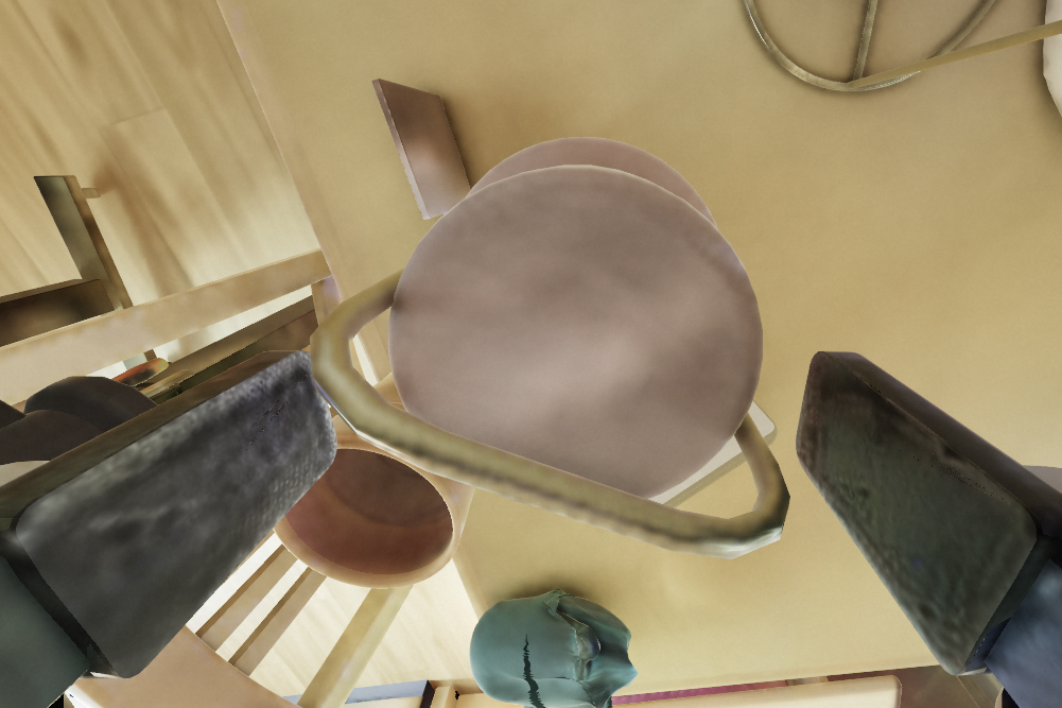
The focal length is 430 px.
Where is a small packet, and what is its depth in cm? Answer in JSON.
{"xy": [442, 171], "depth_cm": 25.5}
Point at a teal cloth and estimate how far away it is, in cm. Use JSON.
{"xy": [585, 640], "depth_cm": 36.1}
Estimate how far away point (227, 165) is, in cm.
98.5
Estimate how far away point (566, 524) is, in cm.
40.6
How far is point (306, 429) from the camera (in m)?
0.070
